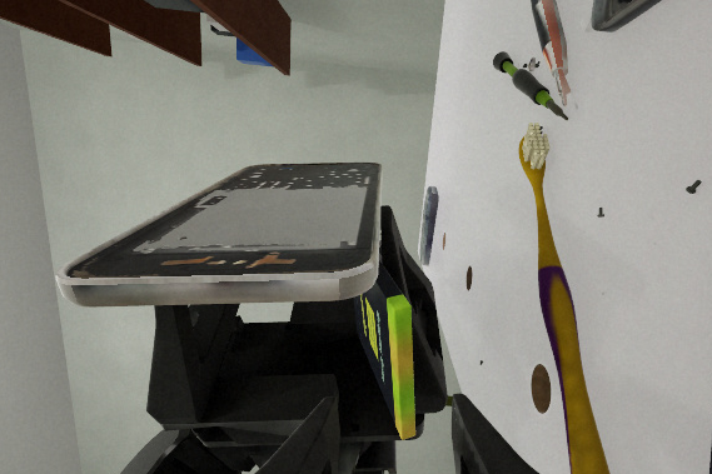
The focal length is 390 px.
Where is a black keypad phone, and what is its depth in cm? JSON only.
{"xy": [429, 206], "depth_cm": 58.4}
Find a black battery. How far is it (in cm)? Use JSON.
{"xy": [374, 328], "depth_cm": 13.2}
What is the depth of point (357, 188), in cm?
15.6
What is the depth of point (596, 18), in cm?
15.2
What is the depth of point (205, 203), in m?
0.140
